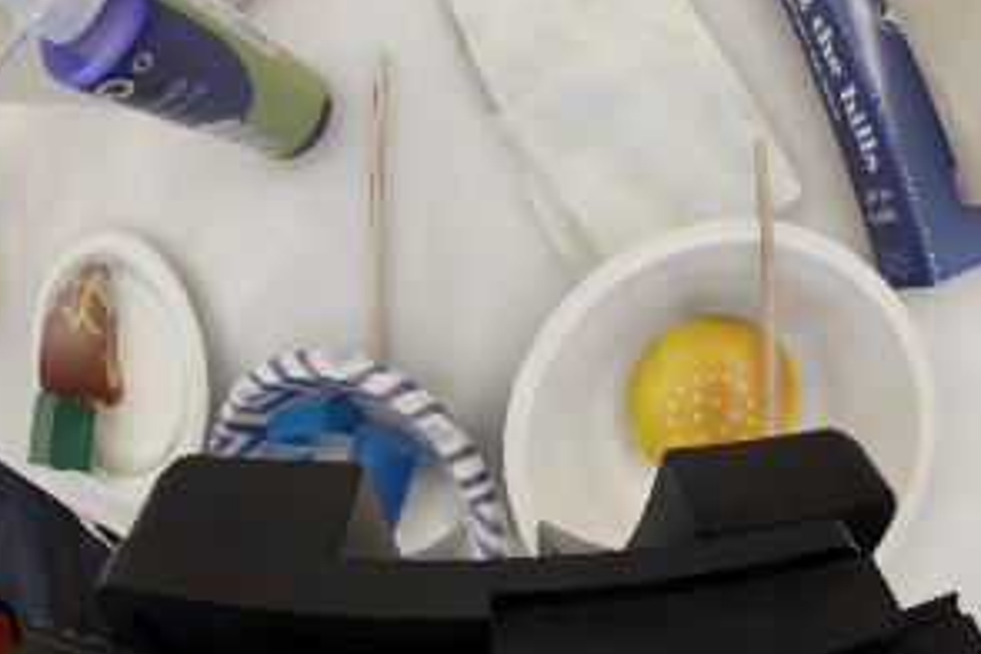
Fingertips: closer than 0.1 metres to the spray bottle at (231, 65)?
nope
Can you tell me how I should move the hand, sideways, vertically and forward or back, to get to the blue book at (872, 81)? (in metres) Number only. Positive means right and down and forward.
(+0.142, -0.110, +0.089)
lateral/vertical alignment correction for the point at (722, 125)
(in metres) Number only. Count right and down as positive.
(+0.092, -0.084)
